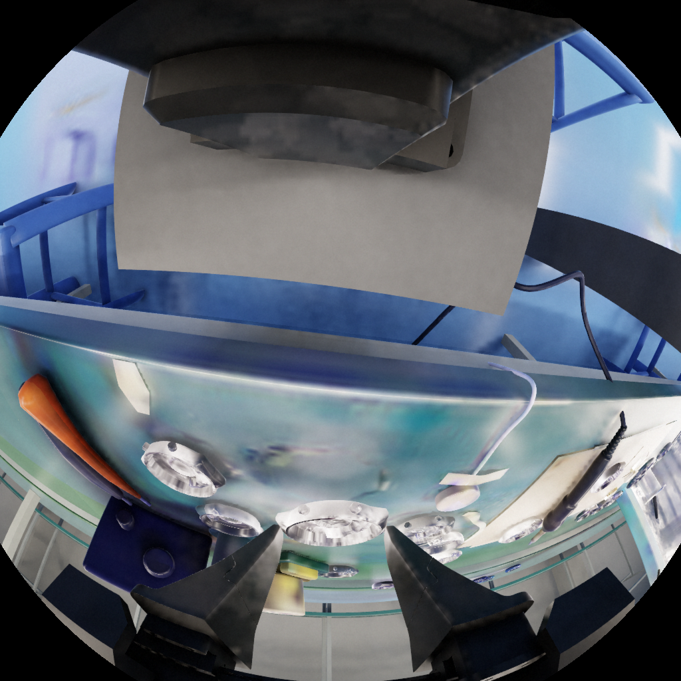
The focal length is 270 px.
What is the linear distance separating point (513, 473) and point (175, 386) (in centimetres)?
20.2

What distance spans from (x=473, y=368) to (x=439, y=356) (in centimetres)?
2.9

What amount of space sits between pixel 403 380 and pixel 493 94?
0.109m

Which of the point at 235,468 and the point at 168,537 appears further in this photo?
the point at 168,537

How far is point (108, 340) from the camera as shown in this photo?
9.7 cm

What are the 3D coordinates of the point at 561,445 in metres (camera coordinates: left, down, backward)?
(-0.149, 0.071, -0.132)

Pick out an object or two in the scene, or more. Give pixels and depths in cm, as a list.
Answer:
- dark cord (598, 354): 14.6 cm
- orange screwdriver (36, 387): 8.5 cm
- dark soldering iron (593, 474): 14.1 cm

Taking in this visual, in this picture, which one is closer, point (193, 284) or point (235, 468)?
point (235, 468)

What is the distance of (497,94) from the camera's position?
0.048 metres

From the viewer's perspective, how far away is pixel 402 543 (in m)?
0.090

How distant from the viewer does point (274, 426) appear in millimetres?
109

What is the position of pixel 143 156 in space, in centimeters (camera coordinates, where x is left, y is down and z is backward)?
(6.1, -5.7, -5.5)

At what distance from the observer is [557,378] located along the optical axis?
0.128 metres

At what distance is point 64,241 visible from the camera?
583 mm

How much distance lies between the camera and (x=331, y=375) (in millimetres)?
105

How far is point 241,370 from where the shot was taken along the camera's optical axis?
9.8cm

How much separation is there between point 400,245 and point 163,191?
0.244 feet

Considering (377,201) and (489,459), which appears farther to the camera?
(489,459)
